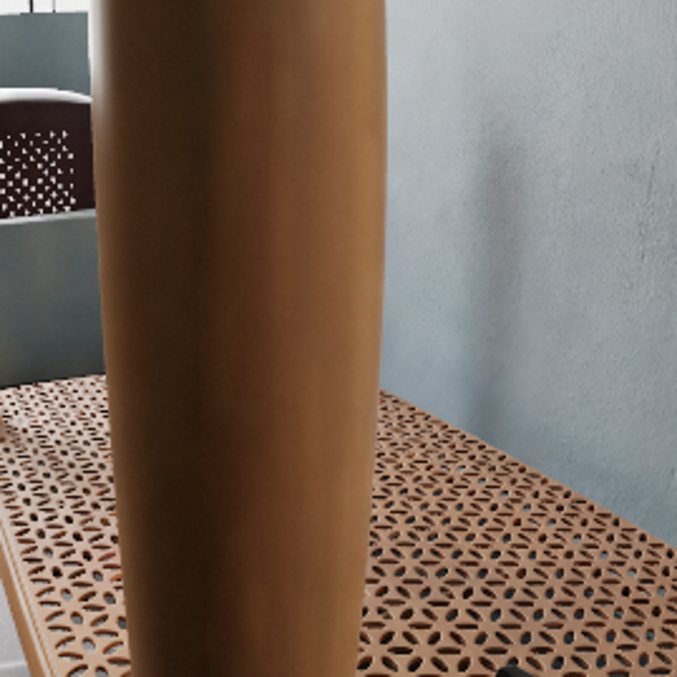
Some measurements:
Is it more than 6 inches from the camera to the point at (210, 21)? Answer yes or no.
No
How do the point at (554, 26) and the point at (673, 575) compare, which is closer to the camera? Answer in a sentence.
Pretty sure it's the point at (673, 575).
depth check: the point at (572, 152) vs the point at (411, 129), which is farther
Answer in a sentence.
The point at (411, 129), it's more distant.
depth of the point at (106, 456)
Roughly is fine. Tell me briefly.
Roughly 24 inches.
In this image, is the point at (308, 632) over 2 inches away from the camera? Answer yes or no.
Yes
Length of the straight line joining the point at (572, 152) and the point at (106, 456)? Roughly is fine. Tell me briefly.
Straight line: 20 inches.
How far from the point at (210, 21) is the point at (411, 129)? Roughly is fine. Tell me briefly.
Just about 35 inches.
